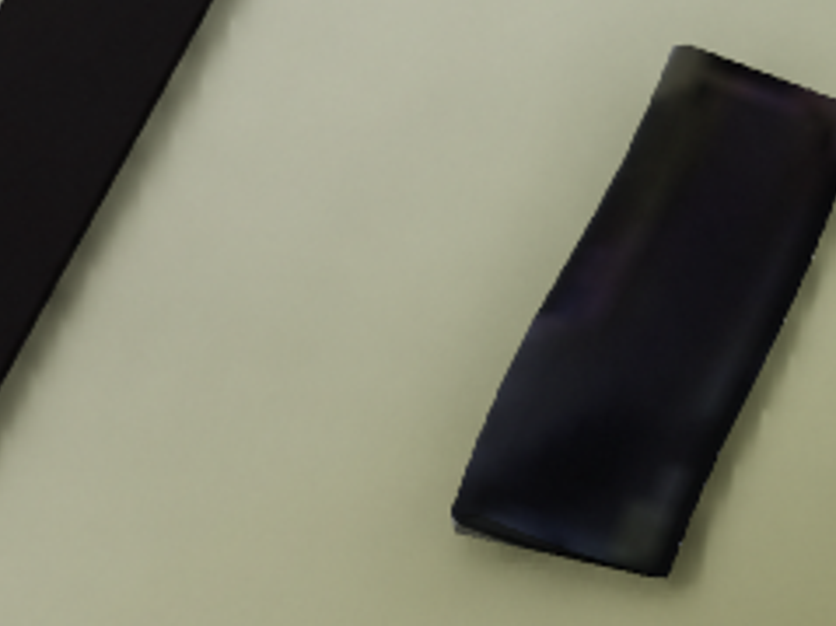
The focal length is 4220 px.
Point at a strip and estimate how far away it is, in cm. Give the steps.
Pixel: (634, 337)
Opposite edges: (560, 275), (762, 367)
Size in pixels = sqrt((762 - 560)**2 + (367 - 275)**2) = 222 px
Real size ~ 1.6 cm
Depth = focal length * real size / size in pixels = 4220 * 1.6 / 222 = 30.4 cm
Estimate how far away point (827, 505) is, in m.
0.295
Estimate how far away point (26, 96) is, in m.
0.315
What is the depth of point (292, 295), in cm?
30.6
